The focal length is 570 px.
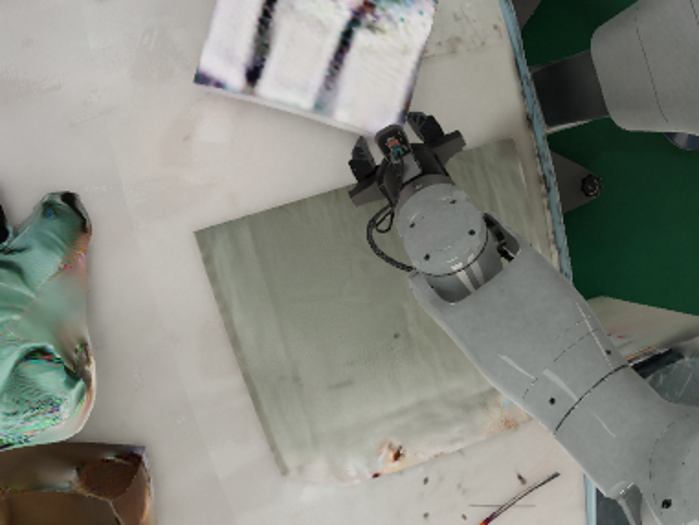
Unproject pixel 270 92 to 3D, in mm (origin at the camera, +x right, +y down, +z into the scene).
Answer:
(-96, -208, 667)

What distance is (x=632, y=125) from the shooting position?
0.651 meters

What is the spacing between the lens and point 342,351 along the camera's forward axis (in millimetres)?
800

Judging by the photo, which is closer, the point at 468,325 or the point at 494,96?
the point at 468,325

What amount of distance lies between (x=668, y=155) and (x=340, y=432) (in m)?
1.432

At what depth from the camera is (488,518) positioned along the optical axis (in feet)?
2.865

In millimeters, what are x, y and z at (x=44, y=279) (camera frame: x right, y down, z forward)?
(-401, 31, 675)

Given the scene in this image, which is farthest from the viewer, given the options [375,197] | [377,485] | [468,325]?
[377,485]

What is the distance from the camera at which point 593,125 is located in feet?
5.114

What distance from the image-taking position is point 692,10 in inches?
17.23

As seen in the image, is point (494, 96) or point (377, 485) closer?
point (494, 96)

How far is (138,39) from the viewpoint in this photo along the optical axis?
27.76 inches

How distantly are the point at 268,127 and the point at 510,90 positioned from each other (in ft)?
1.173

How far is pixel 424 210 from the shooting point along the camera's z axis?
53.0 cm

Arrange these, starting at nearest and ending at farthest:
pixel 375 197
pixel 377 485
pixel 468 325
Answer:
pixel 468 325 → pixel 375 197 → pixel 377 485

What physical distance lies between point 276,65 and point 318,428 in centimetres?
51.3

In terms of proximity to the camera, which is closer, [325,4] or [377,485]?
[325,4]

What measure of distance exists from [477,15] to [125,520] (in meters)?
0.858

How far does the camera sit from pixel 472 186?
79.0cm

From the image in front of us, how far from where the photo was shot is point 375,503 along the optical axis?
2.787 ft

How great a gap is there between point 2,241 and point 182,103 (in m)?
0.321

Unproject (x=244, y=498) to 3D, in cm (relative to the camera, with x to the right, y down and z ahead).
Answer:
(-15.7, 37.0, 82.1)
